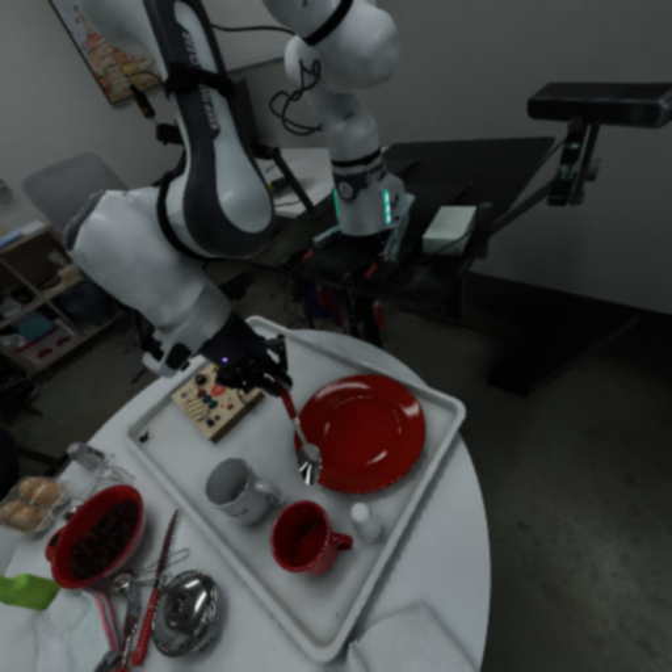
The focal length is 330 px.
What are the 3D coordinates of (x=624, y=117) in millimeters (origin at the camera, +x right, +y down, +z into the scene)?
(323, -245, 368)

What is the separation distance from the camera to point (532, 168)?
95.4 cm

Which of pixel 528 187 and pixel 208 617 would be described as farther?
pixel 528 187

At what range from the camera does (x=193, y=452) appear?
0.713 meters

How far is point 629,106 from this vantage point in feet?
1.171

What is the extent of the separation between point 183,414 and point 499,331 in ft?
4.702

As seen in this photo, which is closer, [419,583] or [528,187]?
[419,583]

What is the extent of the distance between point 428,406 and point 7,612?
33.23 inches

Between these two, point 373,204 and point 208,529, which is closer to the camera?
point 208,529

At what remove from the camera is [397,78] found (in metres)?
1.597

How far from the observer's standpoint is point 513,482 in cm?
119.1

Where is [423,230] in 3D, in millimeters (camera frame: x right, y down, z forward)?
(221, -268, 832)

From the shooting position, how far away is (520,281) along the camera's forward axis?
1893mm

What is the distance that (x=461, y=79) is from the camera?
1.436m

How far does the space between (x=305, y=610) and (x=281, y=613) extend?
0.119 ft

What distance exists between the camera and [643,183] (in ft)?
4.205

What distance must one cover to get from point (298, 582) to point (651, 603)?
1.076m
